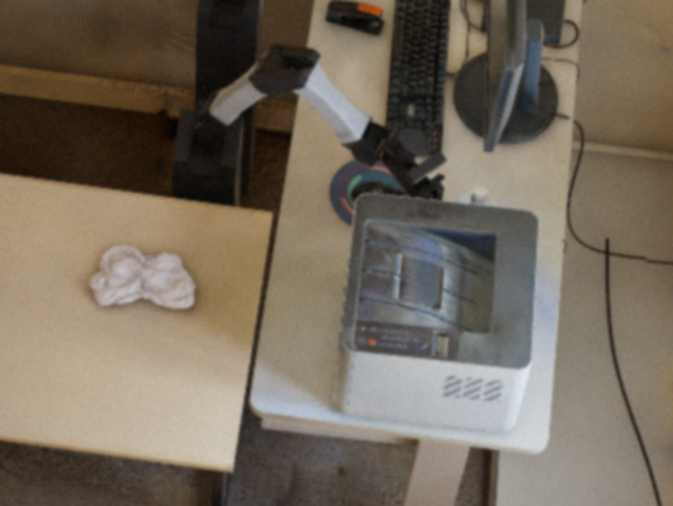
The white cloth at [166, 287] appears at a camera distance of 15.3 ft.
For pixel [429, 409] versus pixel [263, 487], the deeper object is pixel [263, 487].
Of pixel [271, 135] and pixel [243, 378], the one farther from the camera is pixel [271, 135].
The range from the camera to the black monitor at [489, 74] is 15.8 ft.
As far as I can tell, pixel [431, 494] is 16.2 ft from the camera.
Pixel [432, 494] is at a depth of 16.2 ft.
The distance from the camera to pixel [174, 314] is 15.2 ft.
The white cloth at [166, 287] lies at a distance from the black monitor at [489, 74] of about 2.7 ft.
